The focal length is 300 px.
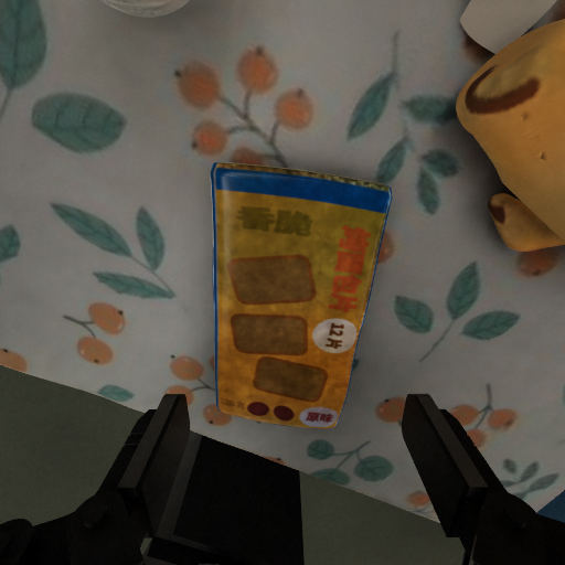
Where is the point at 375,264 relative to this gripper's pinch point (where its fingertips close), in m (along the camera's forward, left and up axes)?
(0.026, -0.041, 0.058)

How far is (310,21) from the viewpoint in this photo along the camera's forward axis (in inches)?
5.28

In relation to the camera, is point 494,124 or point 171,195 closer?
point 494,124

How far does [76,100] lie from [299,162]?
114 millimetres

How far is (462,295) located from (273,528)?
1.043 ft

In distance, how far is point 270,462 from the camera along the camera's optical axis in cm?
39.0

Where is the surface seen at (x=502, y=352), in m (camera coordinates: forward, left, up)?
(0.199, -0.147, -0.047)

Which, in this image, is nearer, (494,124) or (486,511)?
(486,511)

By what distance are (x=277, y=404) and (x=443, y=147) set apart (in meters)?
0.170

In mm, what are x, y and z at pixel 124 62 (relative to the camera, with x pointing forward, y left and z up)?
(140, 75, 104)

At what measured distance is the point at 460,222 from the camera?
16.7 centimetres

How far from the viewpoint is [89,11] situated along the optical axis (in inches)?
5.24

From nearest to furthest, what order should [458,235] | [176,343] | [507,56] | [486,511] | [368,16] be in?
[486,511] → [507,56] → [368,16] → [458,235] → [176,343]

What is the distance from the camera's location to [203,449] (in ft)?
1.186

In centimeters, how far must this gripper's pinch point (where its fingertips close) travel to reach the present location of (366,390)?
10.6

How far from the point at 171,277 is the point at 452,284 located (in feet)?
0.560

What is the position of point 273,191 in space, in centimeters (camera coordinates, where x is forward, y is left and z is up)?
(13.5, 0.4, 4.1)

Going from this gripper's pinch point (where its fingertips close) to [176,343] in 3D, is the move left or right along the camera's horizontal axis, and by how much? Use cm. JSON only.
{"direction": "left", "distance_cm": 7.6}

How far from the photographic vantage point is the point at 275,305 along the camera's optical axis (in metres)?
0.156

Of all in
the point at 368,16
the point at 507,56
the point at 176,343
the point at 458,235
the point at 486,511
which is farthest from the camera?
the point at 176,343

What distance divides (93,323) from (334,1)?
21.7 centimetres

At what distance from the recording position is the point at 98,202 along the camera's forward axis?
0.163 meters

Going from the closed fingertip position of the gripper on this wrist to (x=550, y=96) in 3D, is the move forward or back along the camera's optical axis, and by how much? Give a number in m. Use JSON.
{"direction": "back", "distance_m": 0.027}

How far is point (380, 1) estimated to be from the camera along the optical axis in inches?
5.18

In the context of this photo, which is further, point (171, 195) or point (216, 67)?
point (171, 195)

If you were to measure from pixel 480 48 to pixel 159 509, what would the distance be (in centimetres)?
22.2

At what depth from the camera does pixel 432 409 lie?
0.340 ft
